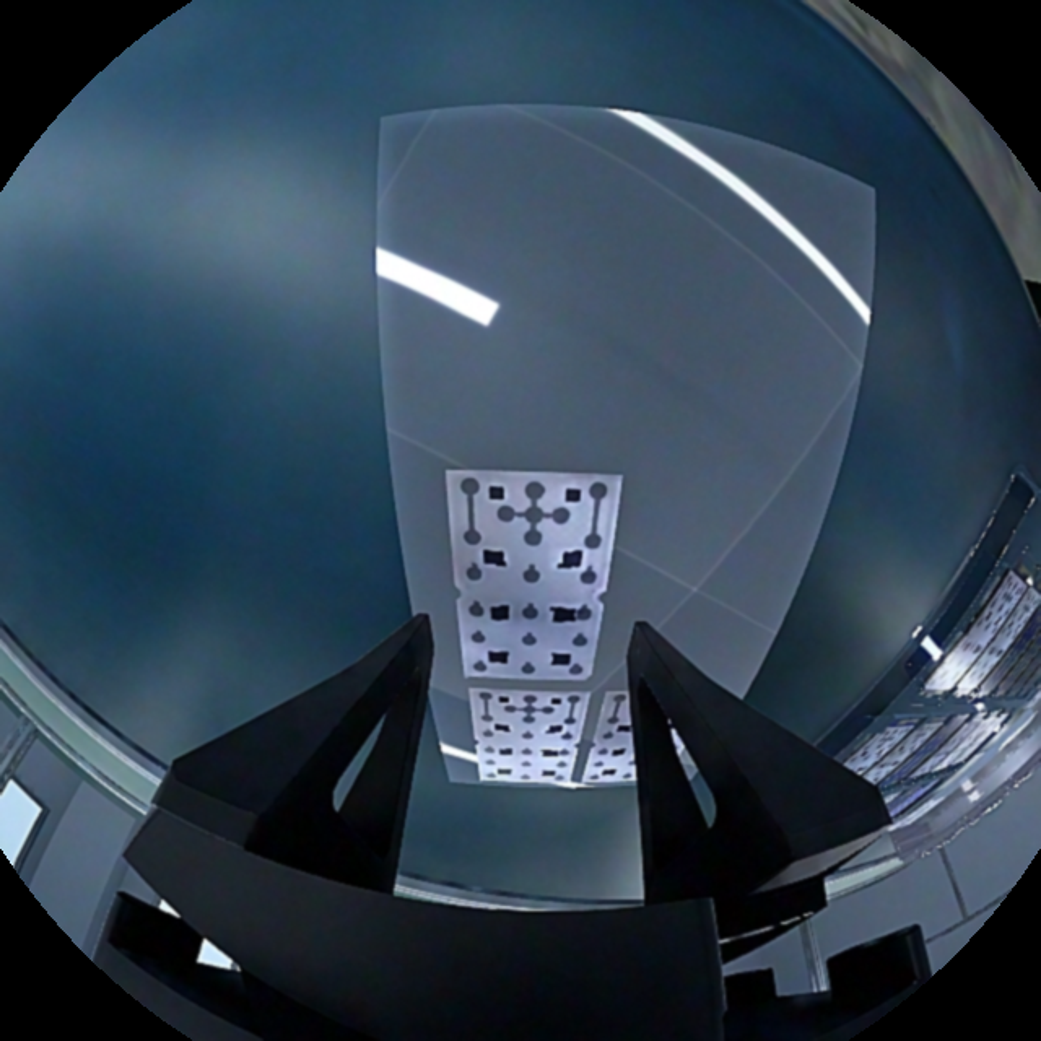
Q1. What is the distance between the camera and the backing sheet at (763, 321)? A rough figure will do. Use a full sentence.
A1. The distance from the camera to the backing sheet at (763, 321) is 8 cm.

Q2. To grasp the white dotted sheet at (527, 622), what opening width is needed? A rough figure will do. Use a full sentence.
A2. In reality, the white dotted sheet at (527, 622) is 4 cm wide.

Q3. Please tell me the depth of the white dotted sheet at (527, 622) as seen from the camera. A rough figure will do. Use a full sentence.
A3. In camera coordinates, the white dotted sheet at (527, 622) has a depth of 13 cm.

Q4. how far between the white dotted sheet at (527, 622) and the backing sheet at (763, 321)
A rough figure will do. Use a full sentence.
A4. Taking depth into account, the white dotted sheet at (527, 622) and the backing sheet at (763, 321) are 11 cm apart.

